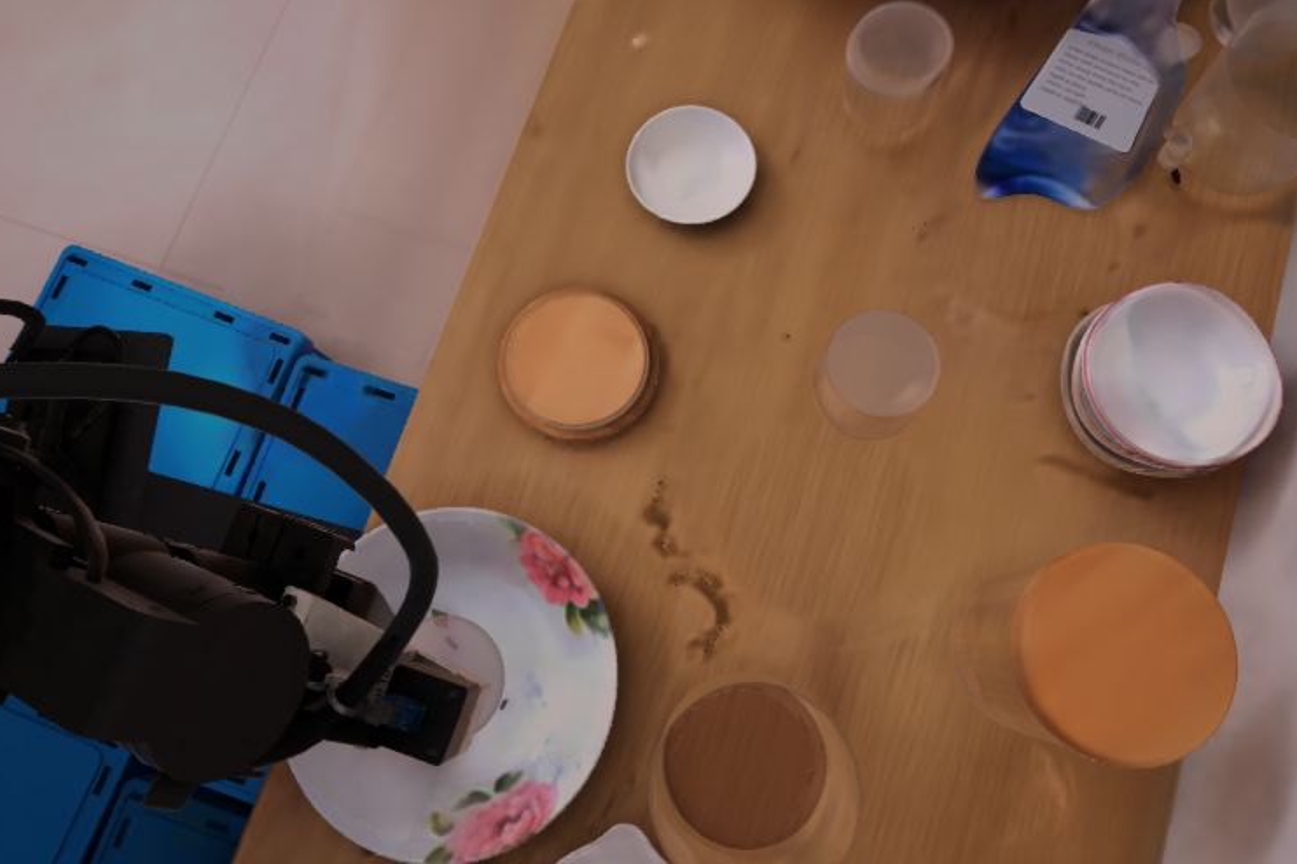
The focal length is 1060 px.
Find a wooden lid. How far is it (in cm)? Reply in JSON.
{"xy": [605, 369], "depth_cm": 67.9}
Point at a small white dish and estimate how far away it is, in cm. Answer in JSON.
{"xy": [691, 140], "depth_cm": 73.0}
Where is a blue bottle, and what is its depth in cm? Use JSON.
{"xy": [1091, 119], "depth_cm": 68.8}
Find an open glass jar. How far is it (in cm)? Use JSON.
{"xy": [766, 737], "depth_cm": 63.8}
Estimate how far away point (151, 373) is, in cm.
29.3
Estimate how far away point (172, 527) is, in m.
0.773
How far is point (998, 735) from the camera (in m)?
0.637
